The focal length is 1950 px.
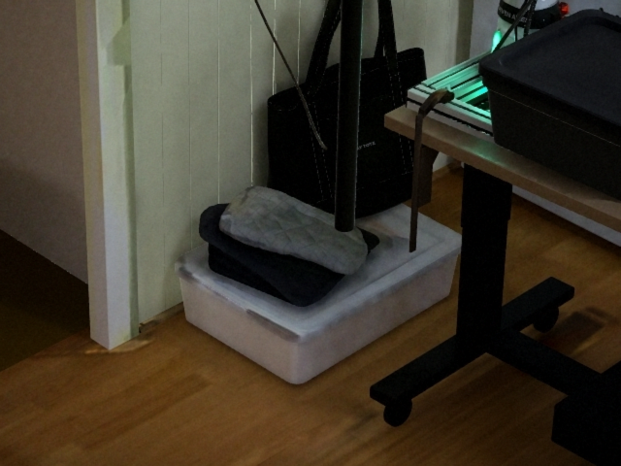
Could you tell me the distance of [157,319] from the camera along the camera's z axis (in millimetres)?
4401

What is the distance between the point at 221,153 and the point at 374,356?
56.5cm

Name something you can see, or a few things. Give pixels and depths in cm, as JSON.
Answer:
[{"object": "black pot holder", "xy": [254, 270], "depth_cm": 422.5}]

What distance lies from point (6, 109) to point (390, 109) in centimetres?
88.9

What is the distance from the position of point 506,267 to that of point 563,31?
108.5 cm

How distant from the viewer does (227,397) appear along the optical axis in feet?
13.706

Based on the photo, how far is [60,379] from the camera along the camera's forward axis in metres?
4.219

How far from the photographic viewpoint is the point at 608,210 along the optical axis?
341.2 cm

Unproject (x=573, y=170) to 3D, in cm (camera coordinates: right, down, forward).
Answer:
(47.0, -11.2, 347.9)

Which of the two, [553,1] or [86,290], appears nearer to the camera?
[553,1]

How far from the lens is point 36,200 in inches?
179.50

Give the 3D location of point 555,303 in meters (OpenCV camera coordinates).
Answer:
(0.546, 0.157, 4.342)

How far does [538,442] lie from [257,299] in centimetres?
67.9

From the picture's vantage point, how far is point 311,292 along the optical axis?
4218 millimetres

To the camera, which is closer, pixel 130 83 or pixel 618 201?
pixel 618 201

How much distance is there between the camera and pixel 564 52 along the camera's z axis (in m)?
3.593

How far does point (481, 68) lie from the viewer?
11.549 ft

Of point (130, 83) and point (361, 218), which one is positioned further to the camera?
point (361, 218)
